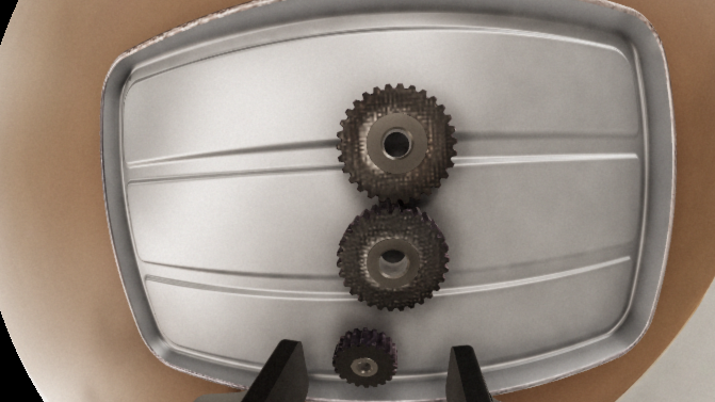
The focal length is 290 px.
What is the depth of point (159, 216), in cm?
8.7
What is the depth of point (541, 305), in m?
0.091
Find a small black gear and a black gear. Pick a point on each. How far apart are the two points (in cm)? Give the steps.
Small black gear: at (362, 350), depth ≈ 8.1 cm
Black gear: at (369, 263), depth ≈ 7.7 cm
Difference in the image plane ≈ 3.2 cm
Depth difference = 8.1 - 7.7 = 0.4 cm
Straight-line distance = √(difference in the image plane² + depth difference²) = √(3.2² + 0.4²) = 3.2 cm
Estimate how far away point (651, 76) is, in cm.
7.8
